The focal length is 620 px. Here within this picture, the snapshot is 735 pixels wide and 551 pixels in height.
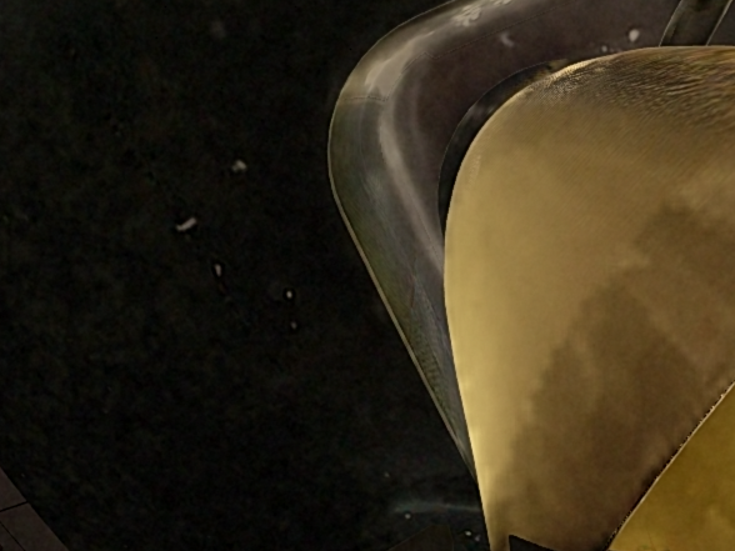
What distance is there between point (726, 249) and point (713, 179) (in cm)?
1.3

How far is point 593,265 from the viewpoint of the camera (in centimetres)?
7.0

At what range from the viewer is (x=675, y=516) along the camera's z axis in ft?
0.52

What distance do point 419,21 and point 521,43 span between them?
0.09 meters

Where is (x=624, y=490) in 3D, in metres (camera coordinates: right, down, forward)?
(0.021, 0.018, 0.045)

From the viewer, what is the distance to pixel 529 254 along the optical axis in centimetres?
9.2

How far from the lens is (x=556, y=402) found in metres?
0.06

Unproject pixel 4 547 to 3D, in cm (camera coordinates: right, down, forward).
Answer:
(-109.6, 80.3, 151.3)

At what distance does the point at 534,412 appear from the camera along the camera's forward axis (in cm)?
6.9

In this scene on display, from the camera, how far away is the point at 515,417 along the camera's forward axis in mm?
76

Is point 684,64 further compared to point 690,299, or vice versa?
point 684,64

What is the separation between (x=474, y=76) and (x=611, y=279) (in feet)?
0.80

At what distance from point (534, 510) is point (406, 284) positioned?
20.5 cm

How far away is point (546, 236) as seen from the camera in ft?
0.29

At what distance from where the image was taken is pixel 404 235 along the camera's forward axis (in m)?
0.29

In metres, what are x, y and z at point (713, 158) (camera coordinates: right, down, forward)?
(0.038, -0.013, 0.061)

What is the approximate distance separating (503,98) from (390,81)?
0.198 ft

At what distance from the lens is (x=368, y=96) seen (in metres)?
0.26

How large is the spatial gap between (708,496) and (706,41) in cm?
15.1

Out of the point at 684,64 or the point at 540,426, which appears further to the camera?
the point at 684,64
